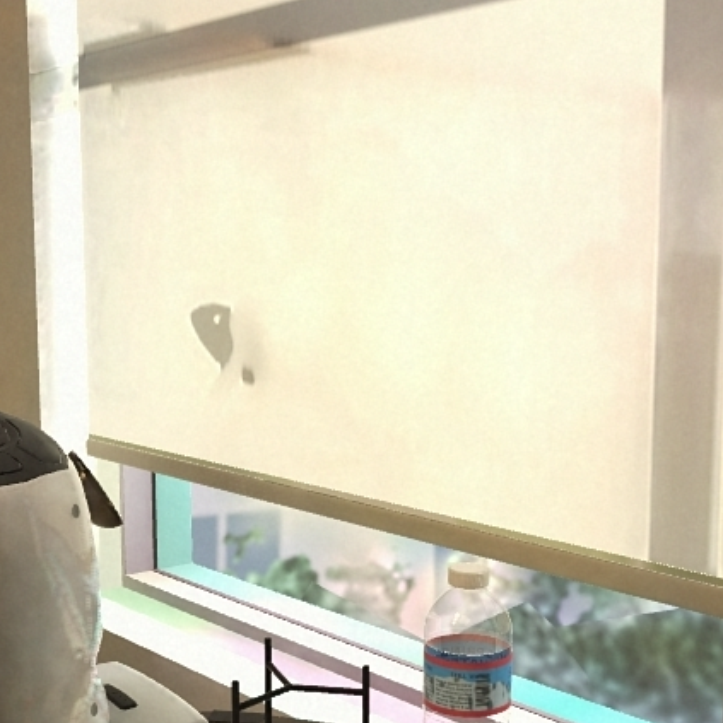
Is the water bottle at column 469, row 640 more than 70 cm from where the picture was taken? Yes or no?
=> yes
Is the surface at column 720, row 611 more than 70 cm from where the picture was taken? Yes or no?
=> yes
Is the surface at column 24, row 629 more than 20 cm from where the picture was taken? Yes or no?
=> yes
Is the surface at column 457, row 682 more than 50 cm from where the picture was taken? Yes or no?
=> yes
